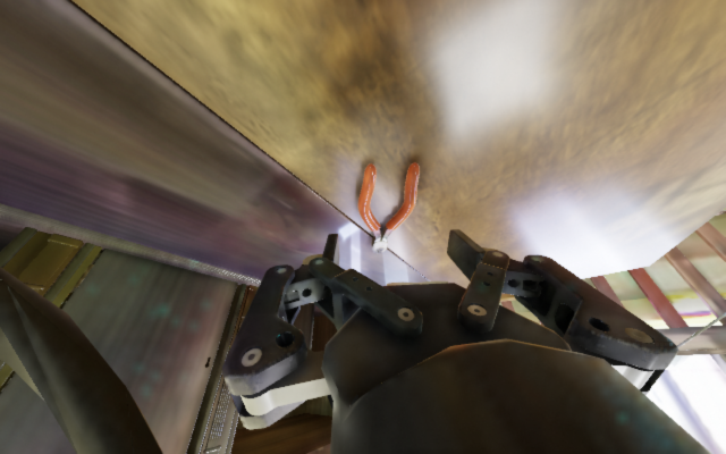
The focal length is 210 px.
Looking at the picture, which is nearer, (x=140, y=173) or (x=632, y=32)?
(x=632, y=32)

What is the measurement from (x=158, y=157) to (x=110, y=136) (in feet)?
0.072

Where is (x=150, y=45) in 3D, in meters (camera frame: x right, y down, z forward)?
(-0.093, -0.079, 0.092)

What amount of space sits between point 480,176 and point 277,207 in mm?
172

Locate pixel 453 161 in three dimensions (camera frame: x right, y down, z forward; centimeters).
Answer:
(6.6, -4.8, 15.4)

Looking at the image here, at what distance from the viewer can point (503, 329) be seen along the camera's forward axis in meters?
0.074

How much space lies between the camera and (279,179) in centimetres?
15.9

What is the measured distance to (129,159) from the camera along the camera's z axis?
14.0 centimetres

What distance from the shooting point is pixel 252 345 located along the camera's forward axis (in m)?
0.067

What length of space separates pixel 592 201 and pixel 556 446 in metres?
0.271

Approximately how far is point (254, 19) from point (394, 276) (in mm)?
321

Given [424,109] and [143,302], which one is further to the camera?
[143,302]

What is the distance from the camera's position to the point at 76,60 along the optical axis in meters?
0.095

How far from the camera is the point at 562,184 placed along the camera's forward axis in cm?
18.1

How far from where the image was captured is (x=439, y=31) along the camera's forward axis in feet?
0.306

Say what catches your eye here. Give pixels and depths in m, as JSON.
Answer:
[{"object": "red pliers", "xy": [366, 196], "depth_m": 0.165}]

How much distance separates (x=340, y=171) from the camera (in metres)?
0.156

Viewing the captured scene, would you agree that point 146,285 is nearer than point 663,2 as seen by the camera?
No
